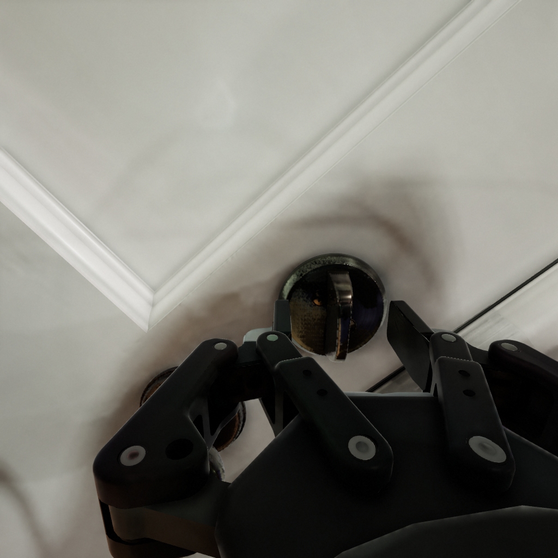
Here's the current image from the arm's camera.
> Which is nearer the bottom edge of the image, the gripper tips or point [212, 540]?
Point [212, 540]
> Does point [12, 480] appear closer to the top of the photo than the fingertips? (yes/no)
No
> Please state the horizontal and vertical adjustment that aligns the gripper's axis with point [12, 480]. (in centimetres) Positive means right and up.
[-21.8, -13.8]
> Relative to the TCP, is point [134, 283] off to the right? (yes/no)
No
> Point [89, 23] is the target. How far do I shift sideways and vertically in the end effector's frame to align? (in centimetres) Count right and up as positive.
[-12.4, 14.1]
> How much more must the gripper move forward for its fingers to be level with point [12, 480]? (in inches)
0.9
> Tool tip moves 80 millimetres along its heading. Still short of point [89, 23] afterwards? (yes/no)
No
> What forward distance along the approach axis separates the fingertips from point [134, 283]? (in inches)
1.4
